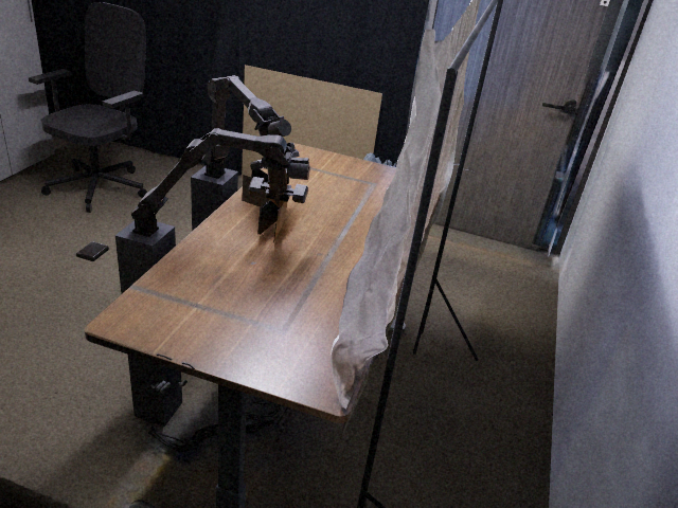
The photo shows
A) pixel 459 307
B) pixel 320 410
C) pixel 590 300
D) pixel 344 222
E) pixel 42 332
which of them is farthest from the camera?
pixel 459 307

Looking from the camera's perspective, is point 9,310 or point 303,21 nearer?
point 9,310

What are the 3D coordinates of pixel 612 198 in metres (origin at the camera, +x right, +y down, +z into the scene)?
(1.237, -0.251, 2.746)

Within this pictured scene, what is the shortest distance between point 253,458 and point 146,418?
1.555ft

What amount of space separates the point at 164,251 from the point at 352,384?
35.10 inches

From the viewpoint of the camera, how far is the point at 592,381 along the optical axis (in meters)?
2.196

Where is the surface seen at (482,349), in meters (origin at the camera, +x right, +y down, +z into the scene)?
(0.726, 0.485, 3.074)

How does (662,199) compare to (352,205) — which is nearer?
(662,199)

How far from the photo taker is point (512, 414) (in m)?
2.723

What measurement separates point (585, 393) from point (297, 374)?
1254 millimetres

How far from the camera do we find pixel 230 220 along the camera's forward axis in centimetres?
216.9

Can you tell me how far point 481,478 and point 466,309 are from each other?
111.1 cm

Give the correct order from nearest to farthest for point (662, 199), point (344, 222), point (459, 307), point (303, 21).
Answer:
point (662, 199), point (344, 222), point (459, 307), point (303, 21)

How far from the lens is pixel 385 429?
2571 mm

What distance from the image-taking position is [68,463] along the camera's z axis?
2268mm

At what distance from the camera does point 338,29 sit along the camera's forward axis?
11.976 ft

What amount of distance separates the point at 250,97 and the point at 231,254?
1.860ft

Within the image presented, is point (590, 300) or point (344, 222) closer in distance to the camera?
point (344, 222)

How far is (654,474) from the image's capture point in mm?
1397

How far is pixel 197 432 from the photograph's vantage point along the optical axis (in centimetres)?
241.1

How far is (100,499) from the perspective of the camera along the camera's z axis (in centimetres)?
216.0

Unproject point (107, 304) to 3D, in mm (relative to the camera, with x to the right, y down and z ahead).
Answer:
(-1162, 253, 3051)

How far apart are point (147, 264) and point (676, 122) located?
1832 mm
